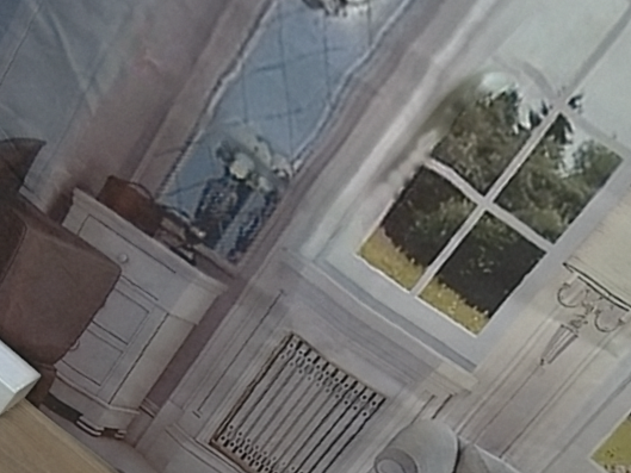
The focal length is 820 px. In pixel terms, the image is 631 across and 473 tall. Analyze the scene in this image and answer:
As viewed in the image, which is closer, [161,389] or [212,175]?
[212,175]

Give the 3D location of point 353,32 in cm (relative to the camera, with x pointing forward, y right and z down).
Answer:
(88.3, 3.9, -21.3)

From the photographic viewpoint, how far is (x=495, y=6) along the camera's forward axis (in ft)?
2.84

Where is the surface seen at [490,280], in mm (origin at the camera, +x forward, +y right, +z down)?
(919, 194, 50)

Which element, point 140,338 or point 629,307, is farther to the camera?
point 140,338

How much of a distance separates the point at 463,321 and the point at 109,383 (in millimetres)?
440

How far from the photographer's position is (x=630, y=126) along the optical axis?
2.836ft

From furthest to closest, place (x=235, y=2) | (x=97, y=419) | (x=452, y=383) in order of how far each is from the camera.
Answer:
(x=97, y=419) → (x=452, y=383) → (x=235, y=2)

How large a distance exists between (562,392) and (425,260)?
226 millimetres

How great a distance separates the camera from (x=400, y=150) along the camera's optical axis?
90.2cm

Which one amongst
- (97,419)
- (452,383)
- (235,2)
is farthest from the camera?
(97,419)

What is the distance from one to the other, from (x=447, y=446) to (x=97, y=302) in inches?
17.90

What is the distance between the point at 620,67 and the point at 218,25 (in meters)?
0.42

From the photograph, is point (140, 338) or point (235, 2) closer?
point (235, 2)

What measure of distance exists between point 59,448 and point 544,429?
23.13 inches

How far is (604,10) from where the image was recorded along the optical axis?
0.85 metres

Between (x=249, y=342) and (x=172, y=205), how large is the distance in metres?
0.19

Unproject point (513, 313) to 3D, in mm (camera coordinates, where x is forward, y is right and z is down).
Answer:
(928, 221, 87)

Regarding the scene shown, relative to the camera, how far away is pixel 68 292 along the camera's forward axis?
3.248ft

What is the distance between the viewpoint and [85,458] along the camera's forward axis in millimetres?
1016

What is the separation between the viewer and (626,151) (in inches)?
34.24

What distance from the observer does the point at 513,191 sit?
2.917 feet

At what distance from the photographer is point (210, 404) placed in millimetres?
999
